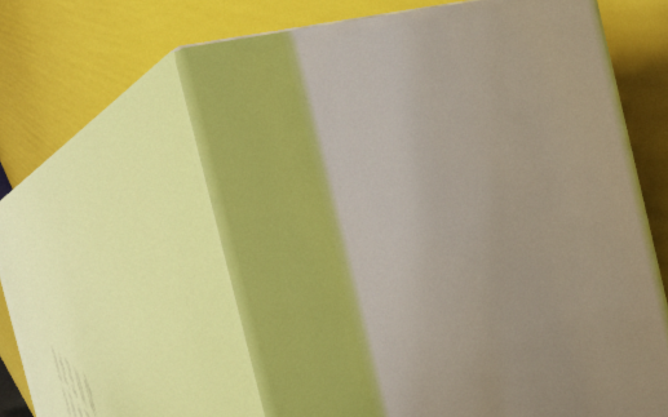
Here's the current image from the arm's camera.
Prompt: What is the distance between the camera and the point at [636, 314], in millimeters?
Response: Somewhere near 71 millimeters.

Prompt: I'd like the distance from the camera to the point at [463, 94]. Report lengths in millimeters.
Response: Estimated at 63 millimeters.

Prompt: Let me know the depth of the point at [500, 9]. Report lengths in millimeters.
Response: I'd say 66 millimeters.

Prompt: Please tell me the depth of the point at [545, 269] as seen from the camera. Report lengths in millimeters.
Response: 66 millimeters, roughly.

